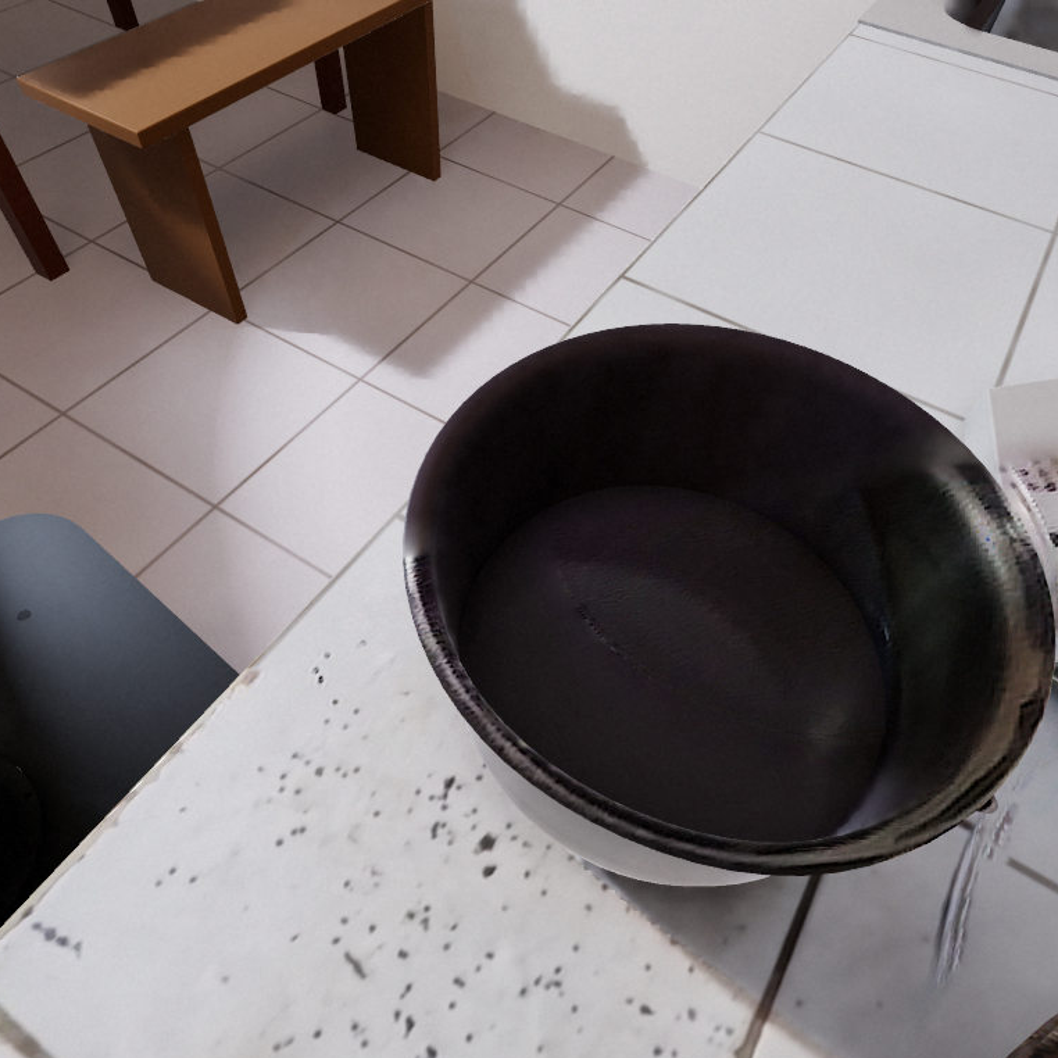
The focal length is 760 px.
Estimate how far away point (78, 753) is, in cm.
71.4
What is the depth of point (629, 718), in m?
0.25
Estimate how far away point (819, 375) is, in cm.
25.4
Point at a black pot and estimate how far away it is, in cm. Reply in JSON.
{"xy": [711, 618], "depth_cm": 27.7}
